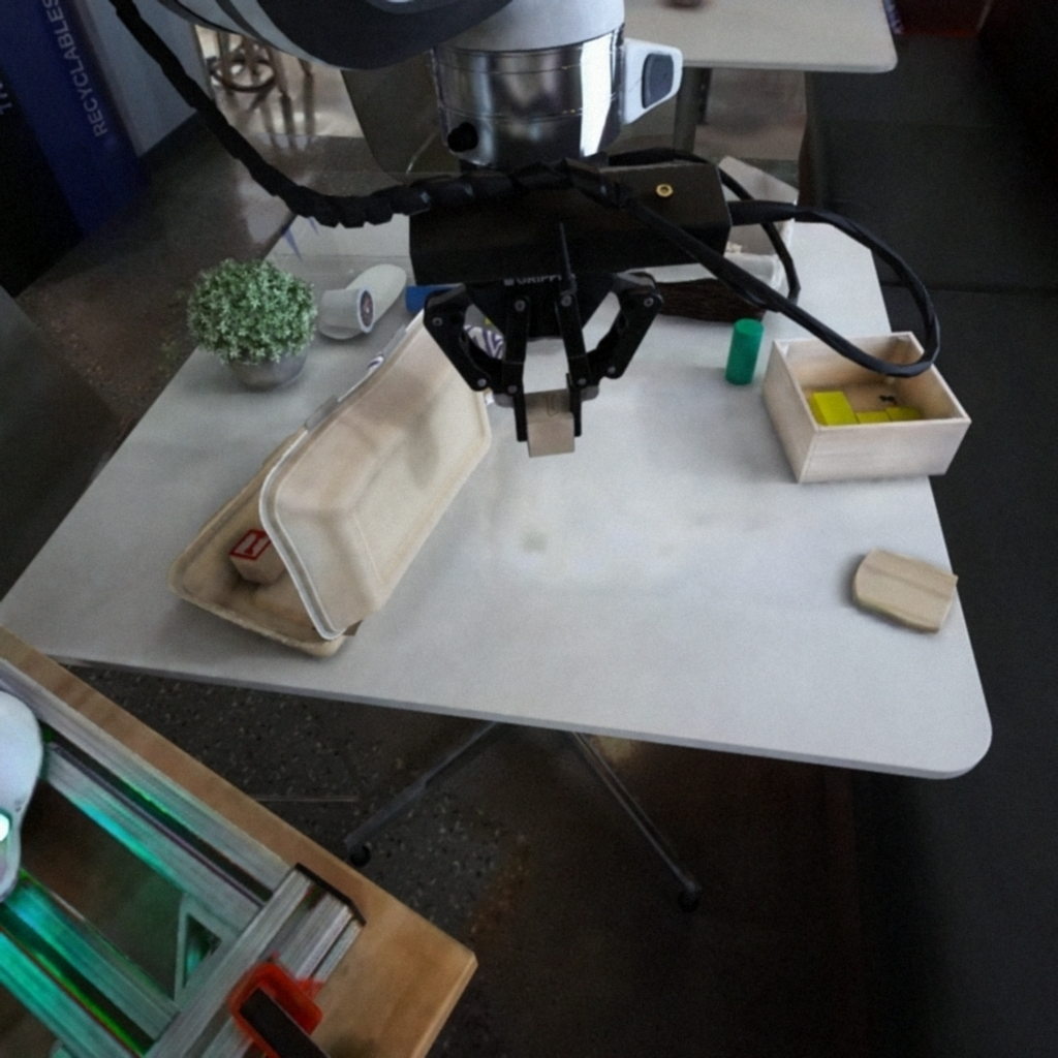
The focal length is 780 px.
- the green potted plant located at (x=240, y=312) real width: 12.3cm
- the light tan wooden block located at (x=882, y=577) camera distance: 61.1cm
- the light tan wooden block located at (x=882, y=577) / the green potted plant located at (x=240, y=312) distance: 61.7cm
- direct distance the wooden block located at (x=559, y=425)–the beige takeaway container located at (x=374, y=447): 11.7cm
